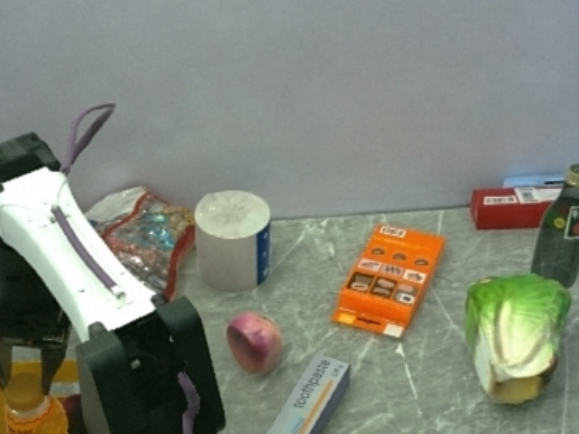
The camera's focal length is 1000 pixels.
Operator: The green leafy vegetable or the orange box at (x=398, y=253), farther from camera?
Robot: the orange box
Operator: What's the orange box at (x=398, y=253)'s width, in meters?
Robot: about 0.11 meters
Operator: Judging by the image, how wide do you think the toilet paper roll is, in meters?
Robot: about 0.11 meters
